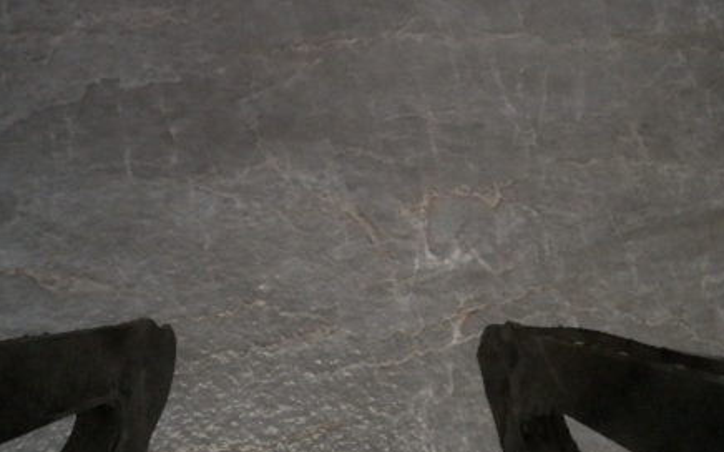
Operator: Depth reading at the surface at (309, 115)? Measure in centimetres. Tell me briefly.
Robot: About 15.7 cm.
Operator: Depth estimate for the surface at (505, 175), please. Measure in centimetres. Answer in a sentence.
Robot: It's about 17.4 cm away.
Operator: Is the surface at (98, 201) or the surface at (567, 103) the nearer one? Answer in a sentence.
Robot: It's the surface at (98, 201).
